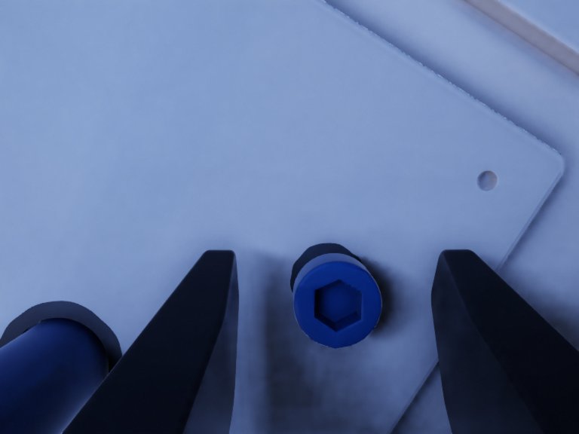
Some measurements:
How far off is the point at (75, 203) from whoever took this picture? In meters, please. 0.101 meters
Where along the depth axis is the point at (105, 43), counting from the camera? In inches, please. 3.9 inches
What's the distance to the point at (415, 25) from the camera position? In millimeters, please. 107 millimeters
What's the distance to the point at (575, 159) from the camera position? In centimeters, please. 10.9 centimeters
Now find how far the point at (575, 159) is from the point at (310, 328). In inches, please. 2.4 inches
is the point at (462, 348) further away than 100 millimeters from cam No
